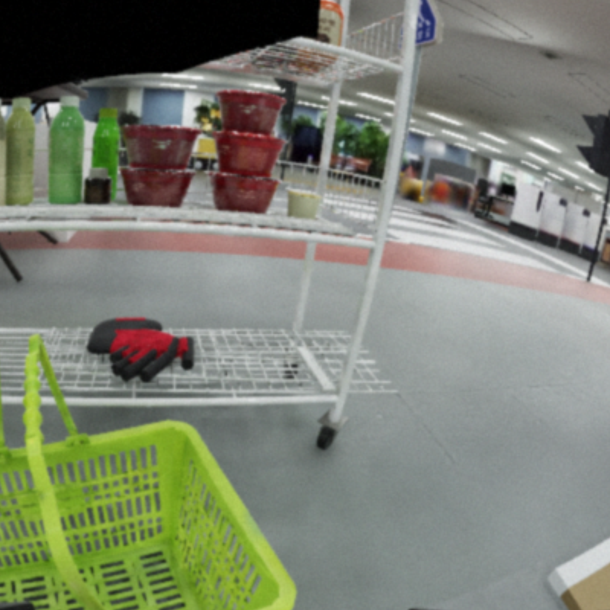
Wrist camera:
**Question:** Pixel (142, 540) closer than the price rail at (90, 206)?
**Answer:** yep

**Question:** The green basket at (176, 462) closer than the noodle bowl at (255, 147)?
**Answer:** yep

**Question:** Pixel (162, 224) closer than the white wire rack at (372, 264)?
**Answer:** yep

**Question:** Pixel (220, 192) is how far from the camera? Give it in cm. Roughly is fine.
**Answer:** around 63 cm

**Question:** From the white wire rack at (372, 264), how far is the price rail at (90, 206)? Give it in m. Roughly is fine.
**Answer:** around 0.43 m

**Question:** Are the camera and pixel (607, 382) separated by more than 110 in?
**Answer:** nope

